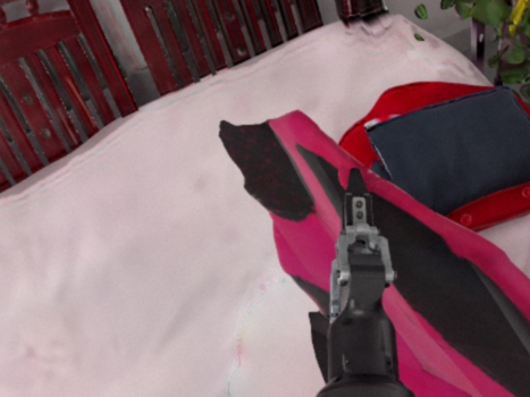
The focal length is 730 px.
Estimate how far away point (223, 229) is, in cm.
149.2
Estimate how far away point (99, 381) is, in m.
1.36
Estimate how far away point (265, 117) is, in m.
1.63
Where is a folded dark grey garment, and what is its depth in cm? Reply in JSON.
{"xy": [419, 158], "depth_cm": 131.1}
